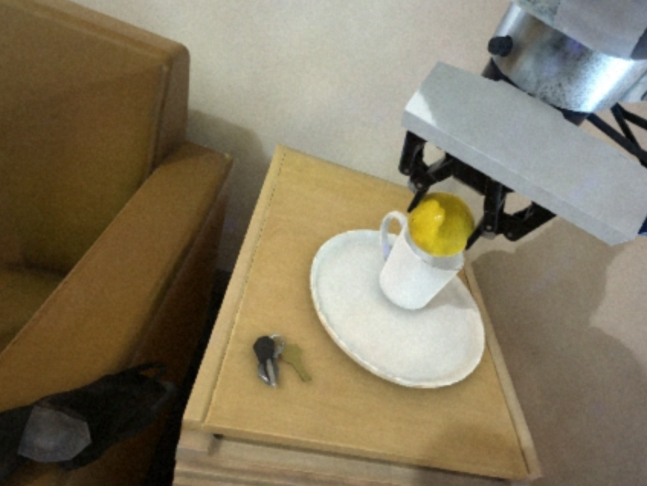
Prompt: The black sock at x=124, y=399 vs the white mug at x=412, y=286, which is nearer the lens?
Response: the black sock

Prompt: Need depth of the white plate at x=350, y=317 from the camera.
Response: ~471 millimeters

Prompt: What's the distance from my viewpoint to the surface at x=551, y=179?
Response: ~175 millimeters

